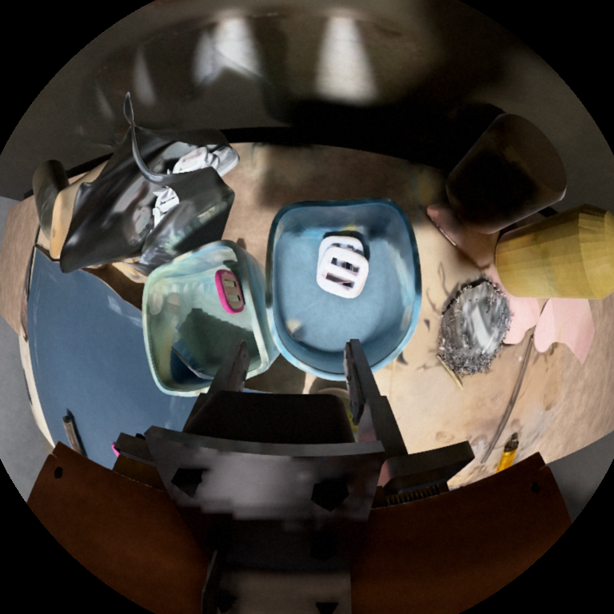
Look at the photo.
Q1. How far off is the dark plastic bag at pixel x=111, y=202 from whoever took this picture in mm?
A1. 150 mm

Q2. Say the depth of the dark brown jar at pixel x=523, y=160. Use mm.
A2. 87 mm

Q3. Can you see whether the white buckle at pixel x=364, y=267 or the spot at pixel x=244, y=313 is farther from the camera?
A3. the spot at pixel x=244, y=313

